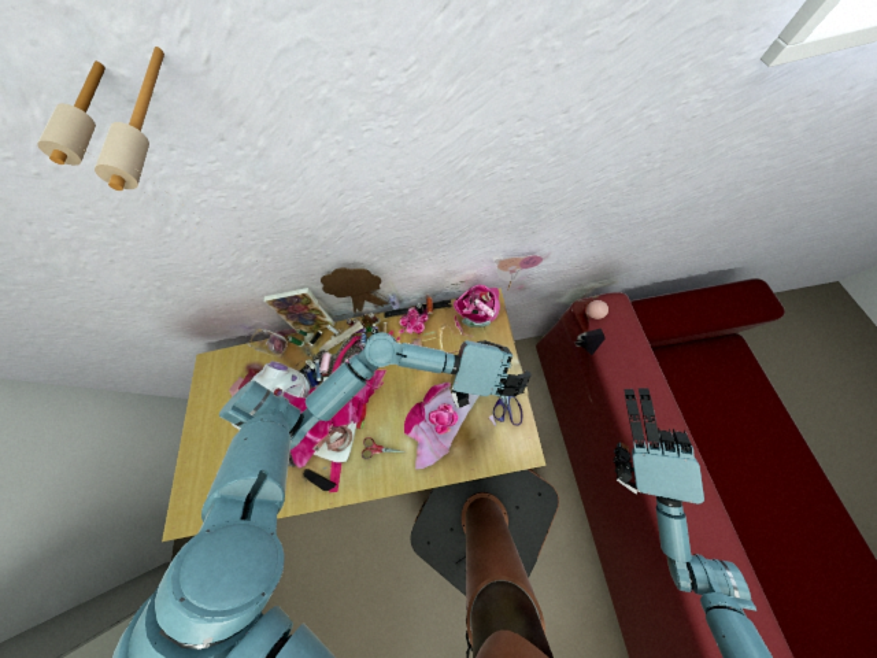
1. need width of the pink basket near (467, 315)
Answer in a sentence.
The width of the pink basket near (467, 315) is 5.2 inches.
2. From this vantage point, how far off is the pink basket near (467, 315)? Answer in a sentence.
The pink basket near (467, 315) lies at roughly 28.8 inches from the camera.
3. What is the distance between the camera and the thread spool near (129, 163)? Answer in a sentence.
Looking through the camera, the thread spool near (129, 163) is about 8.8 inches away.
